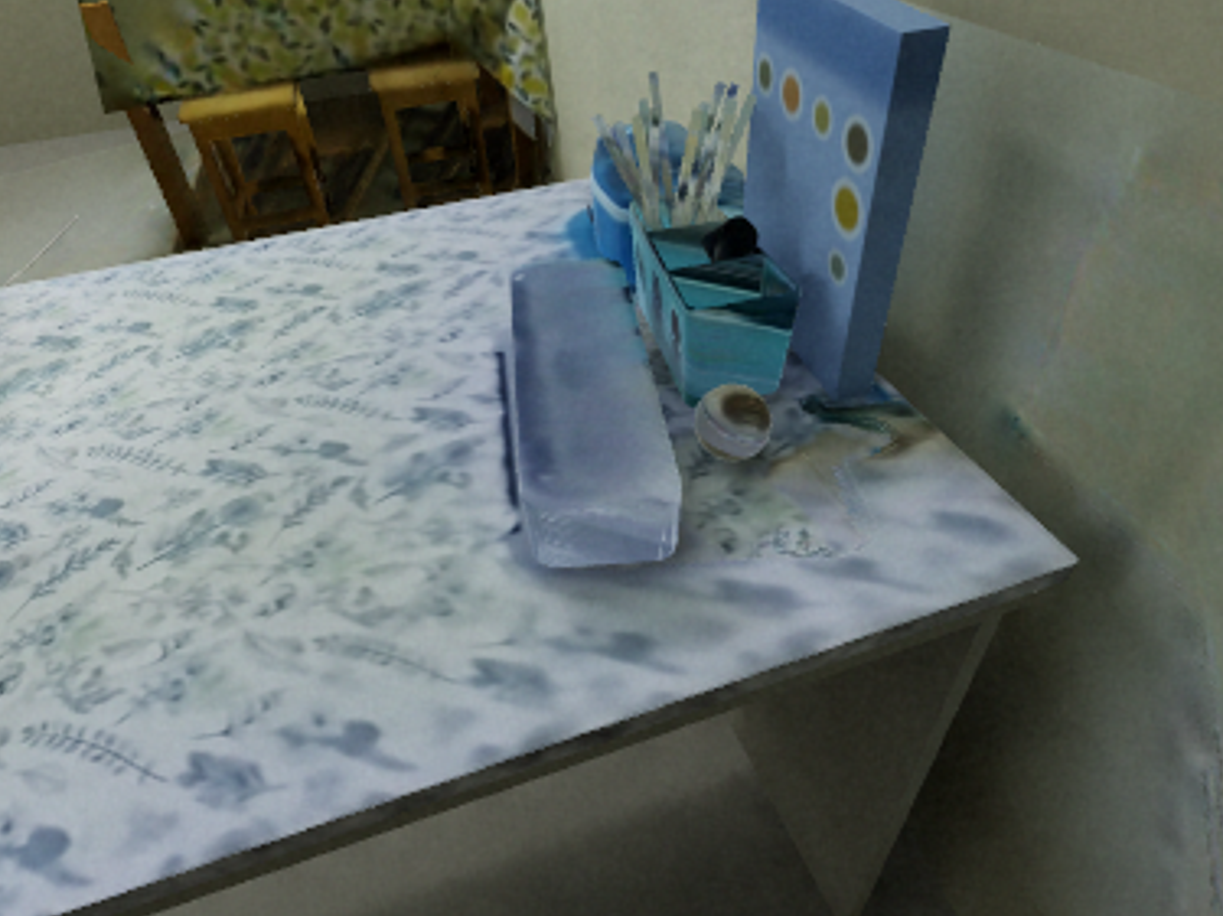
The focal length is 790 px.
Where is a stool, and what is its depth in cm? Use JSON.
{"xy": [432, 89], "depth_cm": 223.3}
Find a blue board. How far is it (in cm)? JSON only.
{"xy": [823, 83], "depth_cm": 57.8}
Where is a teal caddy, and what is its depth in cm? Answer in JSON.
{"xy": [702, 295], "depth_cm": 66.9}
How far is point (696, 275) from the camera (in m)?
0.655
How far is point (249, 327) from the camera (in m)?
0.799
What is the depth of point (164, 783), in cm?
45.4
